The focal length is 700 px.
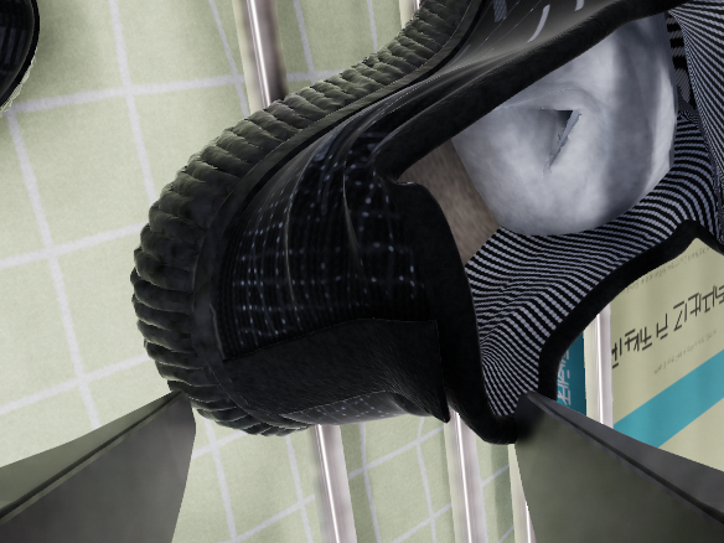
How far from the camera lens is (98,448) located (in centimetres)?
8.9

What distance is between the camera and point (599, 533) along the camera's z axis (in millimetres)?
92

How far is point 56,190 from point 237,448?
0.127m

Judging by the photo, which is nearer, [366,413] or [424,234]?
[424,234]

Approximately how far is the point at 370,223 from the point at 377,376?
0.033 m

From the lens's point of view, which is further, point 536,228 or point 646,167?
point 536,228

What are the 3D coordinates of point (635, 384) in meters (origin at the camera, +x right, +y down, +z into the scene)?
(0.163, 0.068, 0.418)

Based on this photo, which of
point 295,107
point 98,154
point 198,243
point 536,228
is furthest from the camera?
point 98,154

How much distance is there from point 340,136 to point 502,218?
3.47 inches

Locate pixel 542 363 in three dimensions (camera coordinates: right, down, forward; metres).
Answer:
(0.041, 0.021, 0.157)

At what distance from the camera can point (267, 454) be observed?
299 mm

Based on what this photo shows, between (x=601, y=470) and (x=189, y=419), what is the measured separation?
0.244 ft

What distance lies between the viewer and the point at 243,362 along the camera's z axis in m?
0.156

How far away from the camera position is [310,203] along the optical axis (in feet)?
0.439

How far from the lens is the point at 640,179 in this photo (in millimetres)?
184

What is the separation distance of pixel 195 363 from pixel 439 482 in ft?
0.789

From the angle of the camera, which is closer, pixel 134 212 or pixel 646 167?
pixel 646 167

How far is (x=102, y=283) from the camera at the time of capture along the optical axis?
244mm

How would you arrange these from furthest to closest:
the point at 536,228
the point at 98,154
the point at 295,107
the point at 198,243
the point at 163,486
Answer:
the point at 98,154, the point at 536,228, the point at 295,107, the point at 198,243, the point at 163,486

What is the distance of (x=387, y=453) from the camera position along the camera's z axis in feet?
1.127

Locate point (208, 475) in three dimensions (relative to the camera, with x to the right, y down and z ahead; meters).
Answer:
(-0.062, 0.083, 0.282)

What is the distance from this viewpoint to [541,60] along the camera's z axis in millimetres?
124

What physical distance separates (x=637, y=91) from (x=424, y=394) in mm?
96
